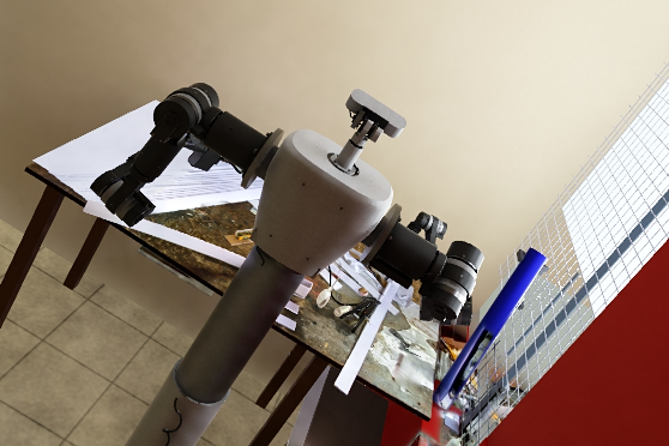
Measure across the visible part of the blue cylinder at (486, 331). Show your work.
Actual span: about 62.0 cm
Edges: (438, 404), (539, 251)
Apparent span = sqrt((539 - 438)^2 + (404 - 251)^2) = 183 px
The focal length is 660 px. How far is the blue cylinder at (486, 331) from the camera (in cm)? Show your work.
Distance from the camera = focal length * actual span / apparent span = 660 * 62.0 / 183 = 223.6 cm
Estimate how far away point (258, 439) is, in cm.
235.4
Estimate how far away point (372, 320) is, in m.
2.347
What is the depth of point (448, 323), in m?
2.032
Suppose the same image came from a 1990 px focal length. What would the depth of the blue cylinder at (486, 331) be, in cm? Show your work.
Distance from the camera = focal length * actual span / apparent span = 1990 * 62.0 / 183 = 674.2 cm
